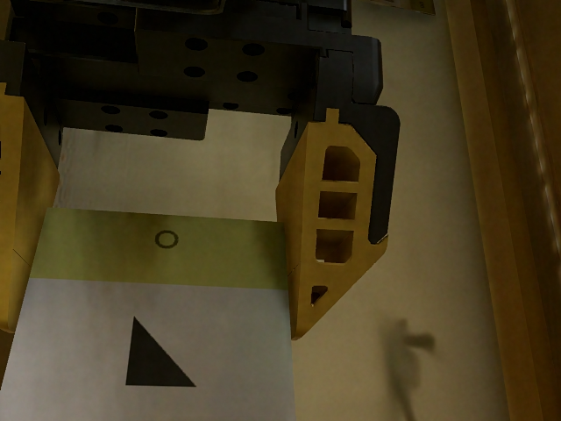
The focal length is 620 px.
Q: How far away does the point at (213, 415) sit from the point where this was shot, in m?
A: 0.157 m
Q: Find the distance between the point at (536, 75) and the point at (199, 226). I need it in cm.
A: 22.0 cm
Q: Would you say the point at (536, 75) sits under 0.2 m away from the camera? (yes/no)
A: no
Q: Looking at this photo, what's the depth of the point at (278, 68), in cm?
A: 18.4 cm
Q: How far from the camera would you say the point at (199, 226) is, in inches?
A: 7.6 in
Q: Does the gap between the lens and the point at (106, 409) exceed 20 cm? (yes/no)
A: no
